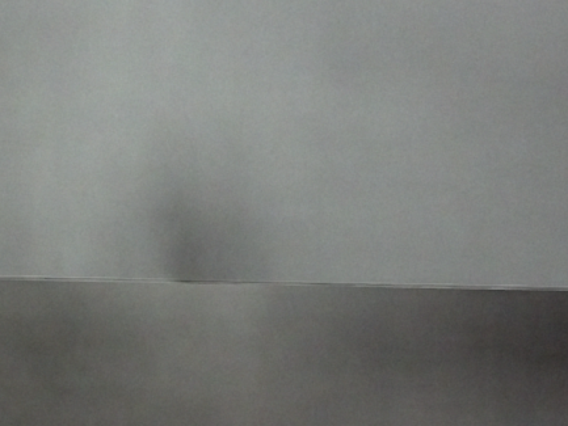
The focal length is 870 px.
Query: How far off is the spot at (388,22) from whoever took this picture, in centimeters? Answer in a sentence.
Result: The camera sees the spot at (388,22) at a depth of 21.2 centimeters.
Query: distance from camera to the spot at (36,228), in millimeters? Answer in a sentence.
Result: In this image, the depth of the spot at (36,228) is roughly 201 millimeters.
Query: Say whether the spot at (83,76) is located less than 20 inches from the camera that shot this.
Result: yes
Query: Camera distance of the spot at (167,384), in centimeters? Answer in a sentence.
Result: The depth of the spot at (167,384) is 36.4 centimeters.
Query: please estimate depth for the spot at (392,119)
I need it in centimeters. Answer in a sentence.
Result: The distance between the lens and the spot at (392,119) is 20.9 centimeters.
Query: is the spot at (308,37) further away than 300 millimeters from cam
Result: no
